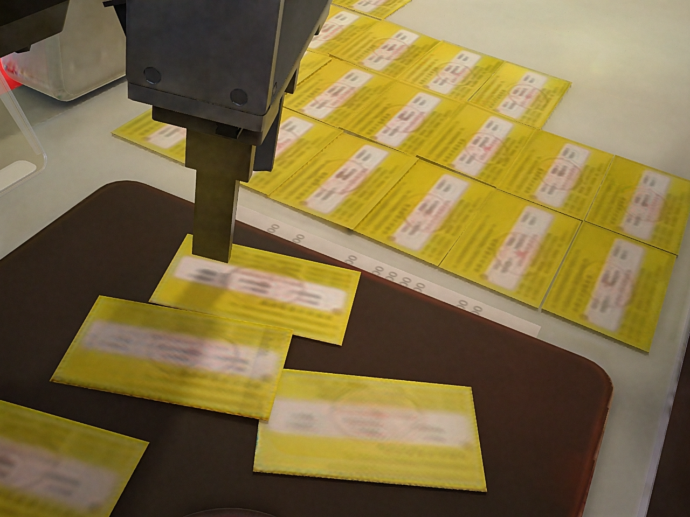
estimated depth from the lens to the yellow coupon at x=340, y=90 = 55.9 centimetres
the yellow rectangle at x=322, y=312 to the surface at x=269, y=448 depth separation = 6.4 centimetres
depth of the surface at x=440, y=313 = 39.1 centimetres
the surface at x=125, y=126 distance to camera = 48.7 centimetres
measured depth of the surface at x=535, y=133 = 54.9 centimetres
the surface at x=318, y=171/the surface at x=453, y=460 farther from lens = the surface at x=318, y=171
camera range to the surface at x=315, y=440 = 32.0 centimetres
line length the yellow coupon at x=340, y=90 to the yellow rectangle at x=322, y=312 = 23.0 centimetres
